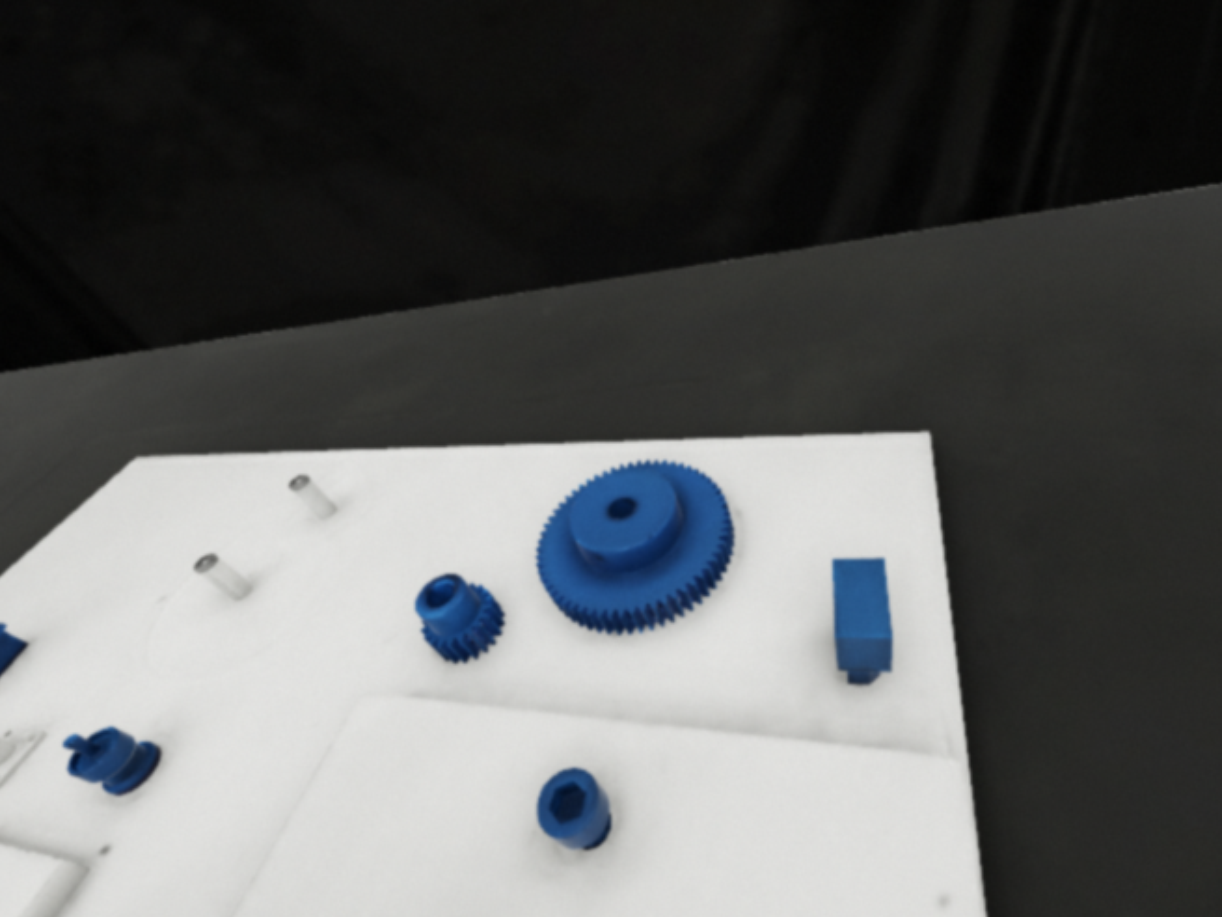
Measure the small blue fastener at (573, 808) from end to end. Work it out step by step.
True size ≈ 1.4 cm
Edges: (536, 808), (608, 808)
Apparent size = 608 - 536 = 72 px
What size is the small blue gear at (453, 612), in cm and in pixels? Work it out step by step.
True size ≈ 2.6 cm
Edges: (426, 585), (487, 646)
Apparent size = √((487 - 426)² + (646 - 585)²) = 86 px
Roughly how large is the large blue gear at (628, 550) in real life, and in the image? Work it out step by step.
True size ≈ 6.0 cm
Edges: (547, 591), (726, 502)
Apparent size = √((726 - 547)² + (591 - 502)²) = 200 px
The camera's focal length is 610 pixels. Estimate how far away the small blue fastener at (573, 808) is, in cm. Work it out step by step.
Distance = focal length × true size / apparent size = 610 × 1.4 / 72 = 11.9 cm
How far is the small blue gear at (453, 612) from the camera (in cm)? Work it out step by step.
Distance = focal length × true size / apparent size = 610 × 2.6 / 86 = 18.4 cm
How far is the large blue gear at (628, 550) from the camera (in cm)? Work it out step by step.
Distance = focal length × true size / apparent size = 610 × 6.0 / 200 = 18.3 cm
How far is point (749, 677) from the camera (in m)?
0.157
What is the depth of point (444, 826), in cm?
13.4
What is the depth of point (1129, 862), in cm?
12.0
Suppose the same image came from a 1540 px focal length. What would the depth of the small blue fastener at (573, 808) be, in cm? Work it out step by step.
Distance = focal length × true size / apparent size = 1540 × 1.4 / 72 = 29.9 cm
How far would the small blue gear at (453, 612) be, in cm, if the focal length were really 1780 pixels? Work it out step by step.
Distance = focal length × true size / apparent size = 1780 × 2.6 / 86 = 53.8 cm
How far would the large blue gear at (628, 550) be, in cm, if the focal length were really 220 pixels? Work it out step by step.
Distance = focal length × true size / apparent size = 220 × 6.0 / 200 = 6.6 cm
